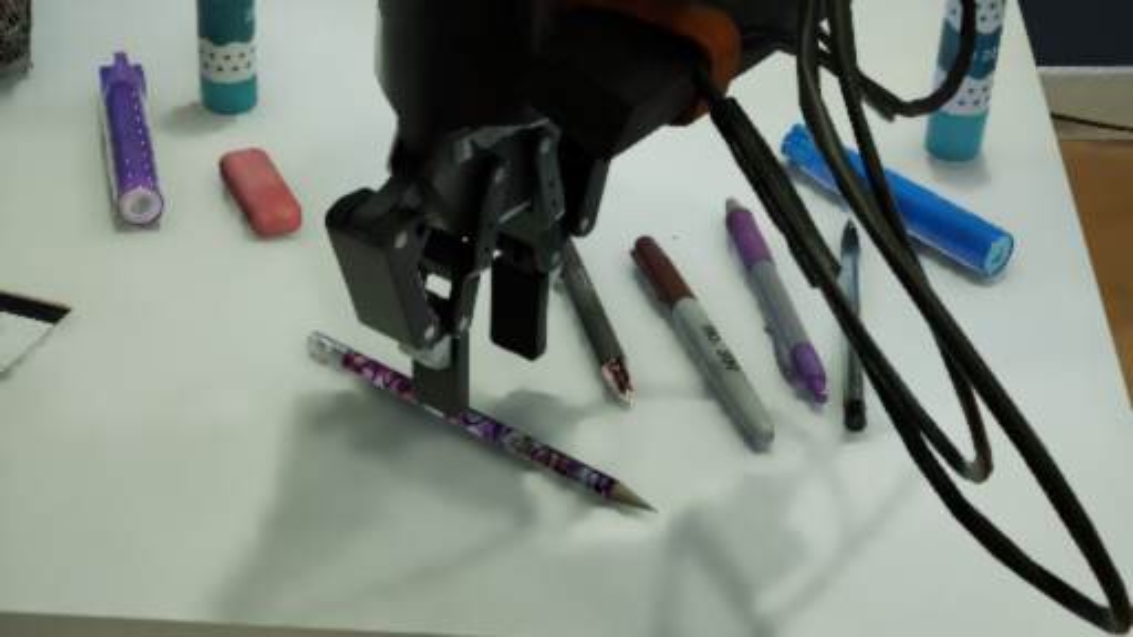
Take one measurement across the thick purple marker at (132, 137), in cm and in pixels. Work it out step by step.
True size ≈ 2.0 cm
Edge pixels: (106, 142), (152, 135)
Size in the image = √((152 − 106)² + (142 − 135)²) = 47 px
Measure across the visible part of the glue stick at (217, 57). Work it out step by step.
True size ≈ 2.6 cm
Edge pixels: (197, 58), (256, 56)
Size in the image = √((256 − 197)² + (58 − 56)²) = 59 px
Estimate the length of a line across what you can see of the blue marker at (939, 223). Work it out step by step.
True size ≈ 2.0 cm
Edge pixels: (929, 244), (951, 203)
Size in the image = √((951 − 929)² + (244 − 203)²) = 47 px
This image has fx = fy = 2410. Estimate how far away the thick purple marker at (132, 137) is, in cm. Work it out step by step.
Depth = focal length × true size / size in the image = 2410 × 2.0 / 47 = 102.6 cm
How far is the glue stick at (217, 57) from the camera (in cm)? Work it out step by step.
Depth = focal length × true size / size in the image = 2410 × 2.6 / 59 = 106.2 cm
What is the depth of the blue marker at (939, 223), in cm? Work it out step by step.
Depth = focal length × true size / size in the image = 2410 × 2.0 / 47 = 102.6 cm
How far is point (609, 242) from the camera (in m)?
1.020
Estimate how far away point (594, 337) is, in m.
0.947
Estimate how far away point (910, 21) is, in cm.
119.8
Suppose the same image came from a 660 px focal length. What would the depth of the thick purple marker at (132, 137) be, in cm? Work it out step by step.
Depth = focal length × true size / size in the image = 660 × 2.0 / 47 = 28.1 cm
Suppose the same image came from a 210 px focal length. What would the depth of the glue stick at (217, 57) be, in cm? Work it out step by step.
Depth = focal length × true size / size in the image = 210 × 2.6 / 59 = 9.3 cm
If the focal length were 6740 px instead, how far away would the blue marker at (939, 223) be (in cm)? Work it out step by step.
Depth = focal length × true size / size in the image = 6740 × 2.0 / 47 = 286.8 cm
